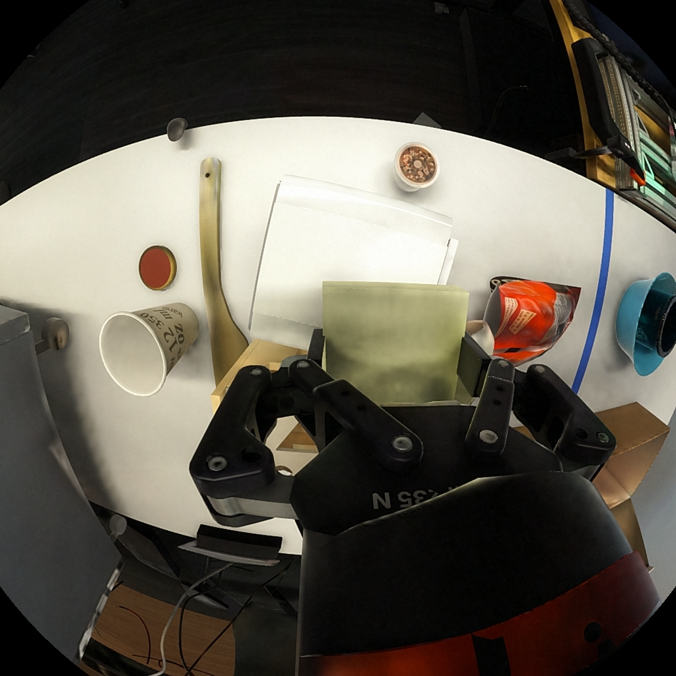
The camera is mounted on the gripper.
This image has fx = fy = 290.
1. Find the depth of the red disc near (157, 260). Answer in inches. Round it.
12 in
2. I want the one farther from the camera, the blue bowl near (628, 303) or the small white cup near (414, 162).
The blue bowl
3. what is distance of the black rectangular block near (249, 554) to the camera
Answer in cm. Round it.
46 cm
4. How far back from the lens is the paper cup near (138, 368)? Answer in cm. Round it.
27 cm
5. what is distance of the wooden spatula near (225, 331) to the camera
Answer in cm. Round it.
33 cm
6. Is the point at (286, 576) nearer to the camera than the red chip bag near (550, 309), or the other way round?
The red chip bag near (550, 309)
